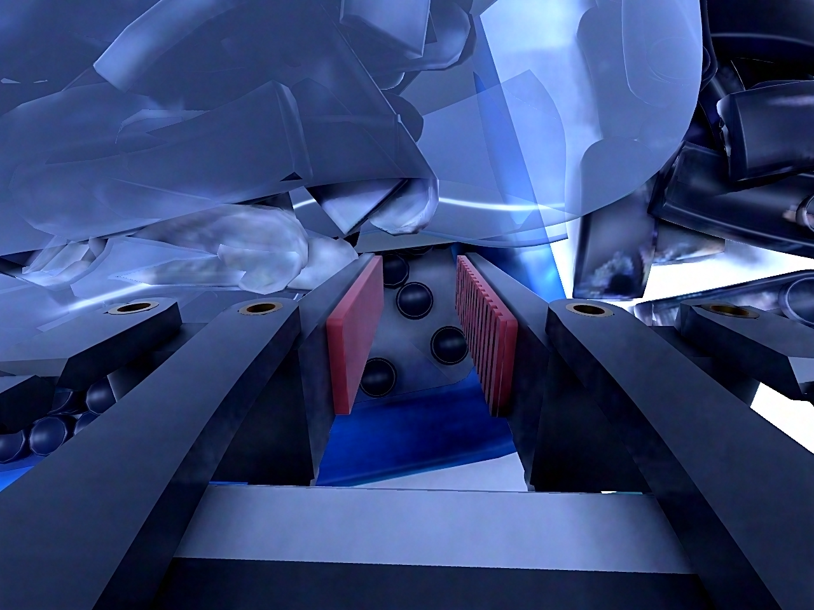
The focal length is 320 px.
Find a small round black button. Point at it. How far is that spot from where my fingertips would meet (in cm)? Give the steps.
Where the fingertips would meet: pixel (419, 282), depth ≈ 12.5 cm
Small round black button: pixel (415, 293), depth ≈ 13.8 cm
Forward = object depth − fingertip depth = 13.8 − 12.5 = 1.3 cm
Right of the fingertips ≈ -0.1 cm
Down from the fingertips ≈ 0.4 cm
Distance = √(forward² + right² + down²) = √(1.3² + (-0.1)² + 0.4²) = 1.4 cm
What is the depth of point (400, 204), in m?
0.098
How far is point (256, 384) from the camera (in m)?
0.033
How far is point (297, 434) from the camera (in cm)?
4.8
